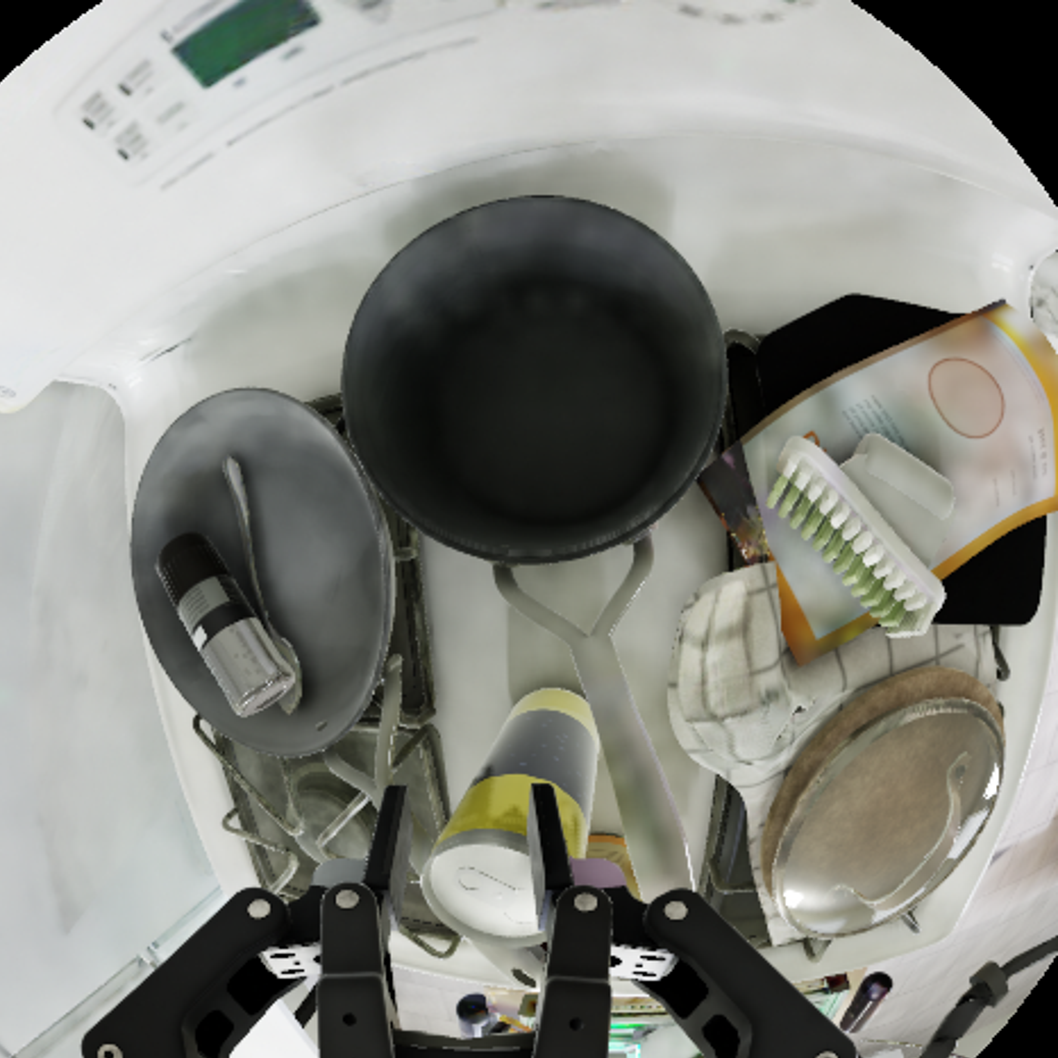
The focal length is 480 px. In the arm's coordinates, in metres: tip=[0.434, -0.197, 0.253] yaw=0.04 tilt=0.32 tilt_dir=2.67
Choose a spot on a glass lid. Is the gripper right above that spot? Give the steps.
Glass lid: at (868, 838)
Where the gripper would land: (546, 657)
Error right in the picture ≈ 0.185 m
Error up in the picture ≈ -0.066 m
Picture right, in the arm's axes = (cos(yaw), sin(yaw)) = (cos(0.04), sin(0.04)) = (0.999, 0.040)
Picture up, in the arm's axes = (-sin(yaw), cos(yaw)) = (-0.040, 0.999)
Move = error right × picture right + error up × picture up = 0.185 × (0.999, 0.040) + (-0.066) × (-0.040, 0.999) = (0.187, -0.059) m
New position = tip + move = (0.434, -0.197) + (0.187, -0.059) = (0.621, -0.256) m
Length of the move = √(0.187² + (-0.059)²) = 0.196 m
Lined up (within 0.02 m)? 0.196 ≥ 0.02, so no
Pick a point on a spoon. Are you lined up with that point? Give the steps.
Spoon: at (237, 493)
Where the gripper would land: (546, 657)
Error right in the picture ≈ -0.186 m
Error up in the picture ≈ 0.100 m
Picture right, in the arm's axes = (cos(yaw), sin(yaw)) = (cos(0.04), sin(0.04)) = (0.999, 0.040)
Picture up, in the arm's axes = (-sin(yaw), cos(yaw)) = (-0.040, 0.999)
Move = error right × picture right + error up × picture up = -0.186 × (0.999, 0.040) + 0.100 × (-0.040, 0.999) = (-0.190, 0.092) m
New position = tip + move = (0.434, -0.197) + (-0.190, 0.092) = (0.244, -0.105) m
Length of the move = √((-0.190)² + 0.092²) = 0.211 m
Lined up (within 0.02 m)? 0.211 ≥ 0.02, so no
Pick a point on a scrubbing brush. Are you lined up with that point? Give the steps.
Scrubbing brush: at (904, 530)
Where the gripper would land: (546, 657)
Error right in the picture ≈ 0.159 m
Error up in the picture ≈ 0.085 m
Picture right, in the arm's axes = (cos(yaw), sin(yaw)) = (cos(0.04), sin(0.04)) = (0.999, 0.040)
Picture up, in the arm's axes = (-sin(yaw), cos(yaw)) = (-0.040, 0.999)
Move = error right × picture right + error up × picture up = 0.159 × (0.999, 0.040) + 0.085 × (-0.040, 0.999) = (0.155, 0.091) m
New position = tip + move = (0.434, -0.197) + (0.155, 0.091) = (0.589, -0.106) m
Length of the move = √(0.155² + 0.091²) = 0.180 m
Lined up (within 0.02 m)? 0.180 ≥ 0.02, so no
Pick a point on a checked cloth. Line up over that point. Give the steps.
Checked cloth: at (732, 700)
Where the gripper would land: (546, 657)
Error right in the picture ≈ 0.095 m
Error up in the picture ≈ 0.003 m
Picture right, in the arm's axes = (cos(yaw), sin(yaw)) = (cos(0.04), sin(0.04)) = (0.999, 0.040)
Picture up, in the arm's axes = (-sin(yaw), cos(yaw)) = (-0.040, 0.999)
Move = error right × picture right + error up × picture up = 0.095 × (0.999, 0.040) + 0.003 × (-0.040, 0.999) = (0.095, 0.007) m
New position = tip + move = (0.434, -0.197) + (0.095, 0.007) = (0.529, -0.190) m
Length of the move = √(0.095² + 0.007²) = 0.095 m
Lined up before the move (within 0.02 m)? 0.095 ≥ 0.02, so no
